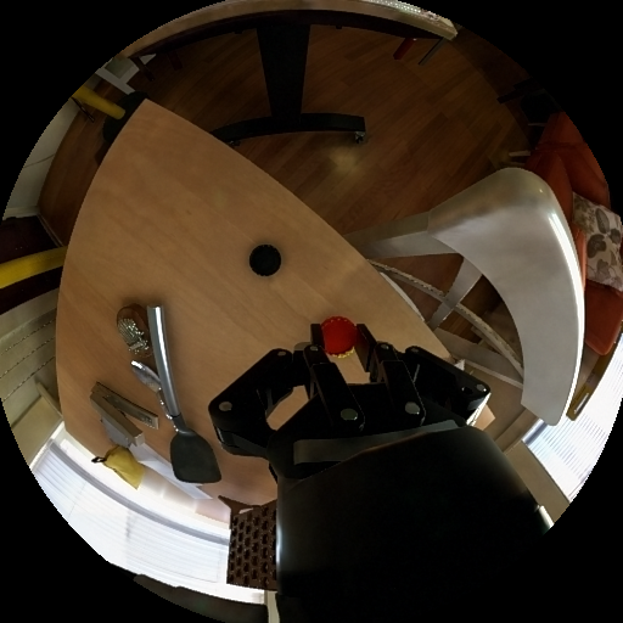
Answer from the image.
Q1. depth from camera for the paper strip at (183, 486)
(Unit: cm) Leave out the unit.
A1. 37.4

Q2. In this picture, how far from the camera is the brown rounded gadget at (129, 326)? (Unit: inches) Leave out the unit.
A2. 8.0

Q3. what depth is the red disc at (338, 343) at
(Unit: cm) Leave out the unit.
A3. 17.1

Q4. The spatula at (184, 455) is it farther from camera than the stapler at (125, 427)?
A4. Yep.

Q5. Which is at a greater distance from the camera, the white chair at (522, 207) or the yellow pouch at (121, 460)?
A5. yellow pouch

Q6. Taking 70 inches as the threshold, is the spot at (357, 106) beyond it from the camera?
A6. Nope.

